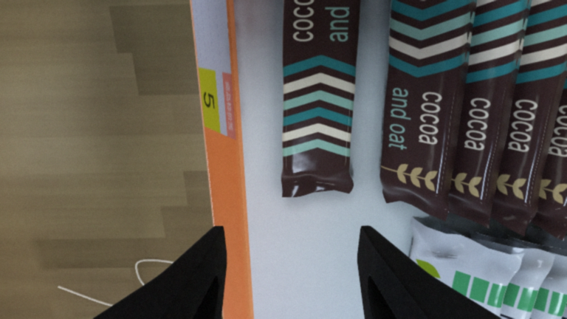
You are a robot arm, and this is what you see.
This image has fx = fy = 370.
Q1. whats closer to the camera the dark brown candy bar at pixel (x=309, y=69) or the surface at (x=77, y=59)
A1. The dark brown candy bar at pixel (x=309, y=69) is nearer.

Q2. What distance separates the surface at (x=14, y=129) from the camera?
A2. It's roughly 1162 mm from the lens.

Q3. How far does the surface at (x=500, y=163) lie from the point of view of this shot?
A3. Looks like 178 mm.

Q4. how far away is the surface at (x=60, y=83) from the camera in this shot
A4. Roughly 1107 mm from the viewpoint.

